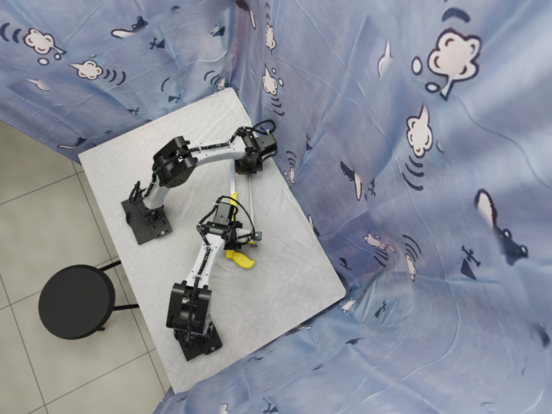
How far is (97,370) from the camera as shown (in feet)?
5.528

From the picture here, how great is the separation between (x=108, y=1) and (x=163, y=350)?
1081 millimetres

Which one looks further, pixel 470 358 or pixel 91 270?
pixel 91 270

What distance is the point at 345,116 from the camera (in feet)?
2.270

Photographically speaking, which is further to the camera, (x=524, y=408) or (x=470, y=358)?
(x=470, y=358)

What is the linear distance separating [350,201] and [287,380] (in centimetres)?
50.1

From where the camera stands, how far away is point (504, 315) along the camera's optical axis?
41.4cm

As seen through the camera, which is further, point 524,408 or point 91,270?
point 91,270

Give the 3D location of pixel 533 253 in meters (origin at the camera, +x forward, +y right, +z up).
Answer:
(0.346, 0.305, -0.055)

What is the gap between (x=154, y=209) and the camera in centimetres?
99.1

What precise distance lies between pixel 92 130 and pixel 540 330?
1.350 metres

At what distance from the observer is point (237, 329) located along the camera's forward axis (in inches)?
43.03

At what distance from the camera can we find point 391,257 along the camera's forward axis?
0.848m

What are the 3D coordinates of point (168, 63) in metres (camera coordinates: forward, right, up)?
(1.008, -0.371, 0.494)

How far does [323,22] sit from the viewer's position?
1.886 ft

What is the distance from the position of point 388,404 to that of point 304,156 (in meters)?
0.690

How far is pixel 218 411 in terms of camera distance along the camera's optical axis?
0.732 metres
